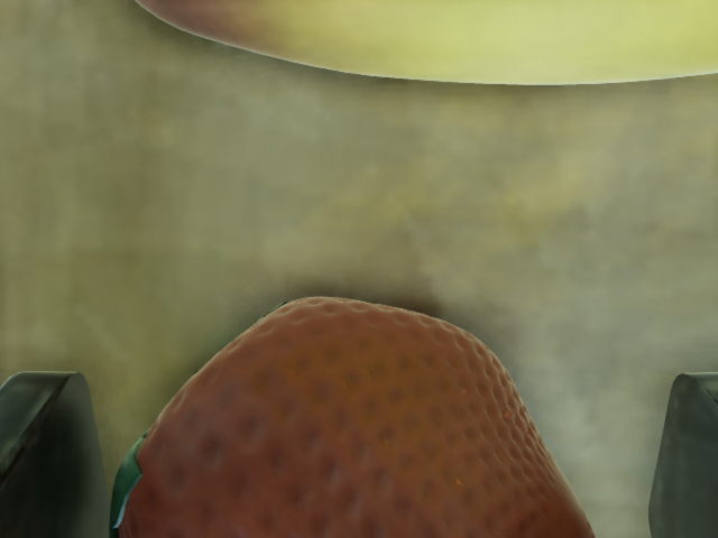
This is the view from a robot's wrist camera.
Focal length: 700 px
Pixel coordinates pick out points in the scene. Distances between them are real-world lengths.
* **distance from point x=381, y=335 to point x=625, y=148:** 4 centimetres
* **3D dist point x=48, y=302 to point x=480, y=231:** 5 centimetres
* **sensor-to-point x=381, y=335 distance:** 6 centimetres
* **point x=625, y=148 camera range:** 8 centimetres
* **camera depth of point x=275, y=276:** 9 centimetres
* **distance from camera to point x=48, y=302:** 9 centimetres
